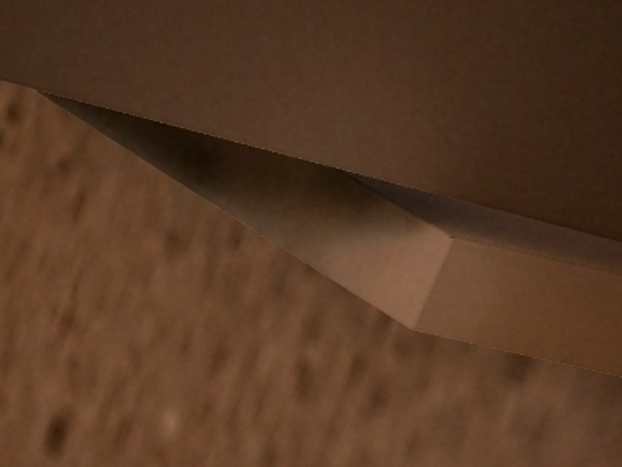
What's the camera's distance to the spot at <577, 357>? 47.6 cm
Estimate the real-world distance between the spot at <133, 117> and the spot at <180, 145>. 1.9 cm
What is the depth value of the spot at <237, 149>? 50.4 cm
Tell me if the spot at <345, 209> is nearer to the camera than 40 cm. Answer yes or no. no
